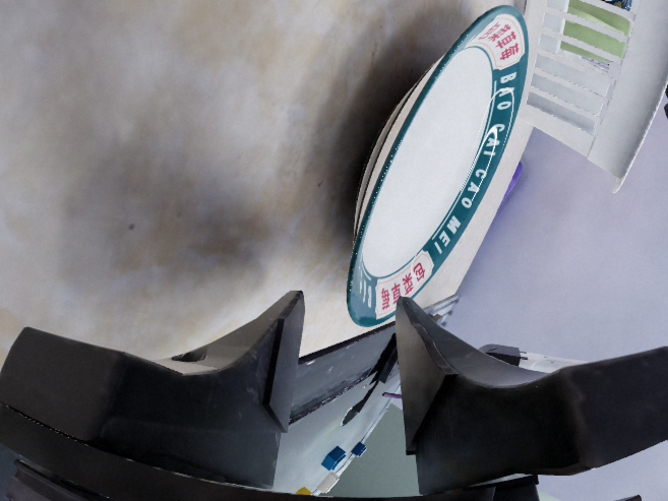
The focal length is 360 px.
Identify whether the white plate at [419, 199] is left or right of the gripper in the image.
right
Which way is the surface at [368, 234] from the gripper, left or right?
right
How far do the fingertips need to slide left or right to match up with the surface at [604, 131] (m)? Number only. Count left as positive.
-0.229
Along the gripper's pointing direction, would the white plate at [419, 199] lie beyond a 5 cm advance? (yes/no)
Yes.
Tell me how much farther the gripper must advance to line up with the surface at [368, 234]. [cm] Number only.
4.3
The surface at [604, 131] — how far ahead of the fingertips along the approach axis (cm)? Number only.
16.4
